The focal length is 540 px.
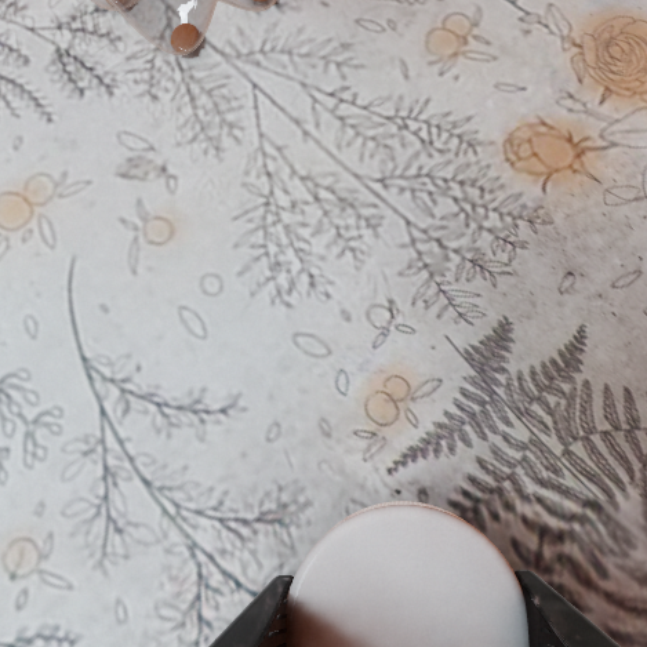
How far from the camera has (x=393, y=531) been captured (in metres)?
0.080

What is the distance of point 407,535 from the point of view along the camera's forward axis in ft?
0.260

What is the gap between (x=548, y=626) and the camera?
63 millimetres

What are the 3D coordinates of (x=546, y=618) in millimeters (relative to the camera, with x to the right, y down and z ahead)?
(30, 41, 64)

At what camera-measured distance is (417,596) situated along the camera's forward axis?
76 mm

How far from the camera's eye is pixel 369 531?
0.264 ft

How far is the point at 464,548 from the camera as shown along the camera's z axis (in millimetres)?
78

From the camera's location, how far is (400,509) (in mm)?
81

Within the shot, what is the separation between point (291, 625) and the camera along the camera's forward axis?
7.7cm

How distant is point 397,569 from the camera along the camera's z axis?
0.078m
